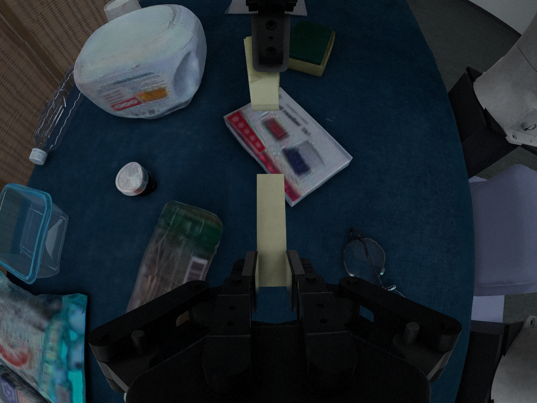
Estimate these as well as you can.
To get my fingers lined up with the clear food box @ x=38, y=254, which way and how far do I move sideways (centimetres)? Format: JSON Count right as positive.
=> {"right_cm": -26.5}
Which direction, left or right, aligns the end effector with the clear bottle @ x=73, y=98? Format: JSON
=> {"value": "left"}
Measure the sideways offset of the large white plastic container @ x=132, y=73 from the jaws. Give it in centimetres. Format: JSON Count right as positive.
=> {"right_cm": -14.4}
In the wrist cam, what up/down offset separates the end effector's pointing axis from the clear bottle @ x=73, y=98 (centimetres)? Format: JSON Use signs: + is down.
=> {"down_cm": -18.2}
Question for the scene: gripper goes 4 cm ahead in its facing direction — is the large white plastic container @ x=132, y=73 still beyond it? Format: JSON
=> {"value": true}
